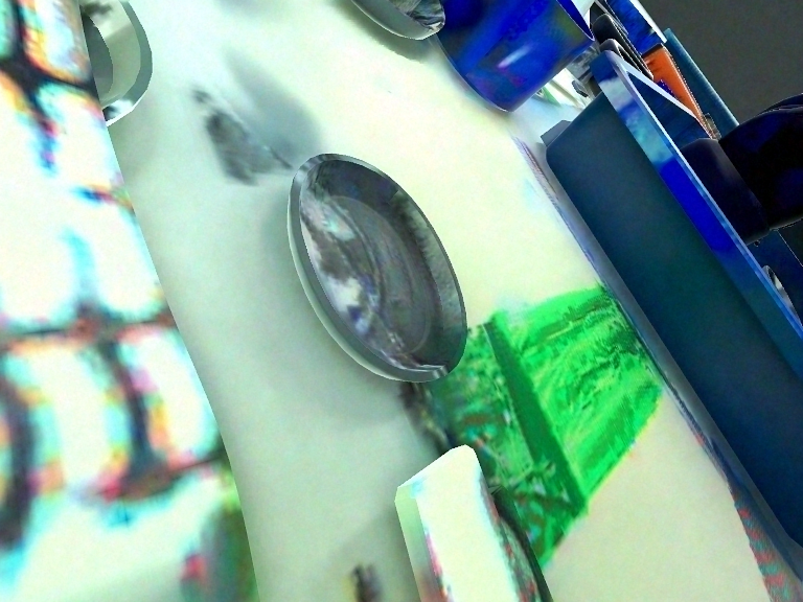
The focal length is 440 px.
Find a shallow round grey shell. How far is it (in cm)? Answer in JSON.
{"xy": [383, 301], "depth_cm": 9.9}
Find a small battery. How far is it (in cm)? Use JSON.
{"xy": [478, 568], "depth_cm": 7.2}
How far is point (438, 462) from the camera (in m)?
0.077
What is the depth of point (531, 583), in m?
0.084
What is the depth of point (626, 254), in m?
0.211
